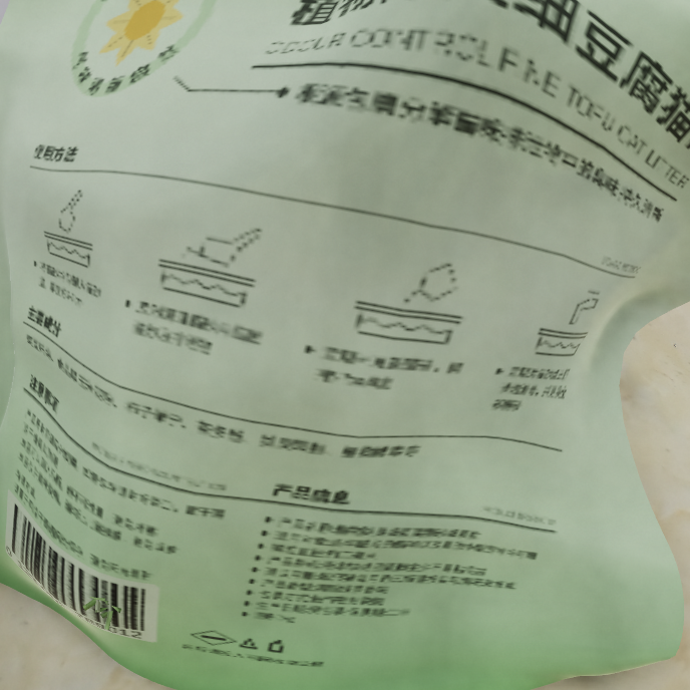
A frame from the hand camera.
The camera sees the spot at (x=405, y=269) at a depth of 9.7cm.
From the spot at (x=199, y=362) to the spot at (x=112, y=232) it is 3.4cm.
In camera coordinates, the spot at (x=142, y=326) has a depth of 10.9cm.
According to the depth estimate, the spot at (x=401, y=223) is 9.1cm from the camera.
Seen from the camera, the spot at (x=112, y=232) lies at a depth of 10.3cm.
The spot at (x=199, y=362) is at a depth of 10.8cm.
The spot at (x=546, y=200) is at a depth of 9.3cm.
